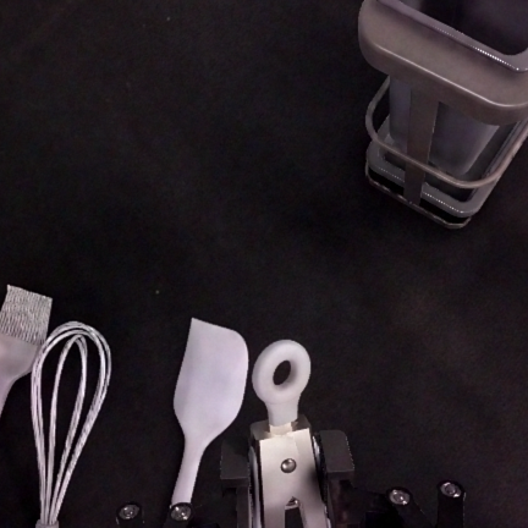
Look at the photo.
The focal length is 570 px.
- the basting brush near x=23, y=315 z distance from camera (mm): 356
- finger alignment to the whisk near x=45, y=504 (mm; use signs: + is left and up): [125, -125]
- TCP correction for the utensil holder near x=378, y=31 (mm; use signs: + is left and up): [-28, 124]
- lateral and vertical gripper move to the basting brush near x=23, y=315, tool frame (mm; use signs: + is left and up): [148, -41]
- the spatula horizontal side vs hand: left
